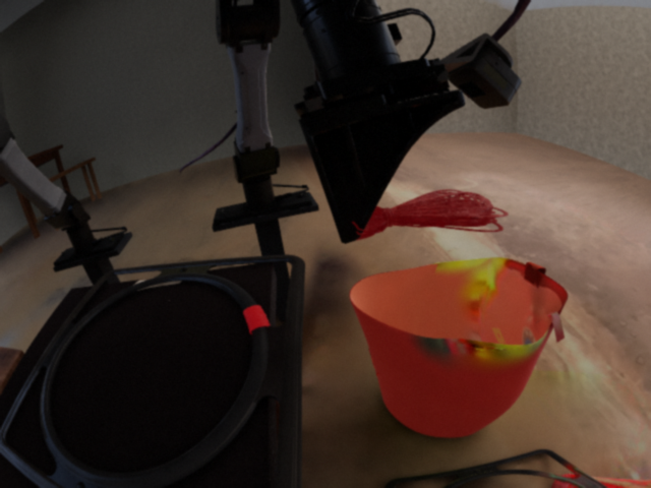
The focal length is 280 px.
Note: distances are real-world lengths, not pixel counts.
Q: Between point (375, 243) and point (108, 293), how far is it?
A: 905 mm
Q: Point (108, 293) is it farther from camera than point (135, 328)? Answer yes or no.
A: yes
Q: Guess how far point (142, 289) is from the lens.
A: 314 mm
